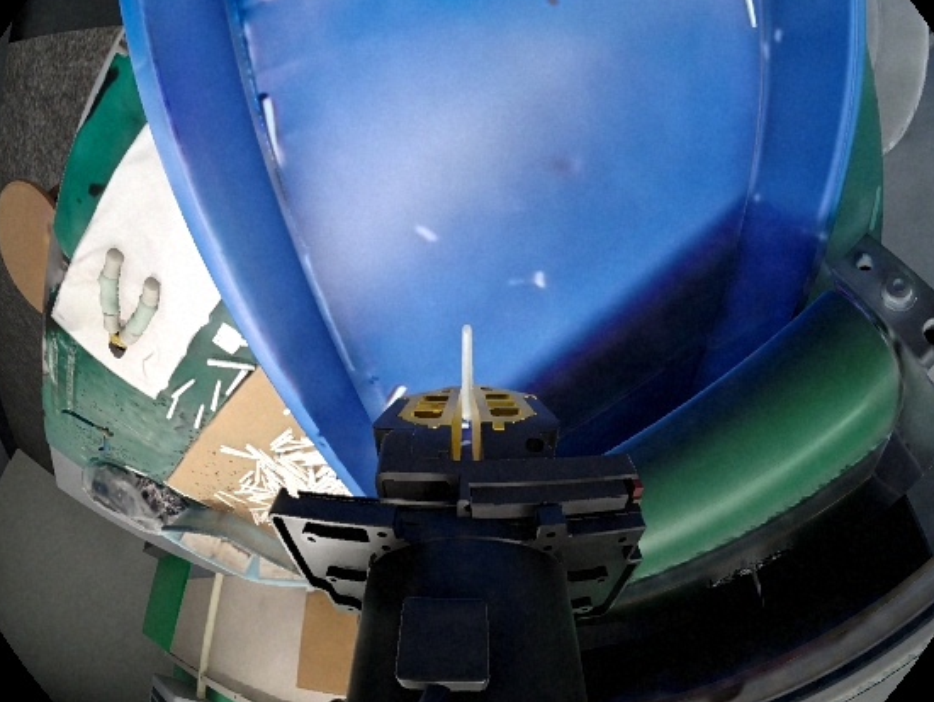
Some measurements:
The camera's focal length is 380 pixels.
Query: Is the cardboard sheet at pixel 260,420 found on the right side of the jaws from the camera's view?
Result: no
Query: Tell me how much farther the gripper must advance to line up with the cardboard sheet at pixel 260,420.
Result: Around 12.9 centimetres to go.
